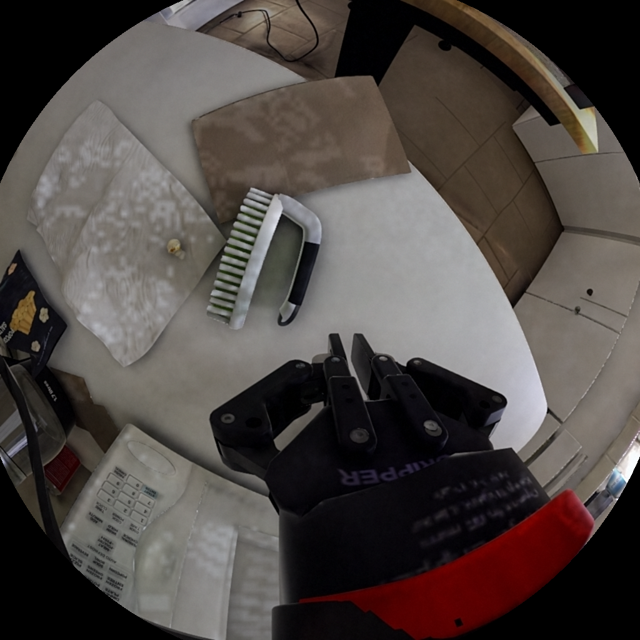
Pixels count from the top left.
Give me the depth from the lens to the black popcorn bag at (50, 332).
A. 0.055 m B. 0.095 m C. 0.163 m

C. 0.163 m

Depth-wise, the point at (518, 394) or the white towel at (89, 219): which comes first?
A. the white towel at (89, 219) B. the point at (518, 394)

A. the white towel at (89, 219)

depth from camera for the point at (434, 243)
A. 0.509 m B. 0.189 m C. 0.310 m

B. 0.189 m

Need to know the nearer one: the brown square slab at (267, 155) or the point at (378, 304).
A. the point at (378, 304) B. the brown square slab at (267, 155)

B. the brown square slab at (267, 155)

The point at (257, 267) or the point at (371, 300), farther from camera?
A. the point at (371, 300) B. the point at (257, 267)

A. the point at (371, 300)

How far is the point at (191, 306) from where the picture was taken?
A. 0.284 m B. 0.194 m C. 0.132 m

B. 0.194 m

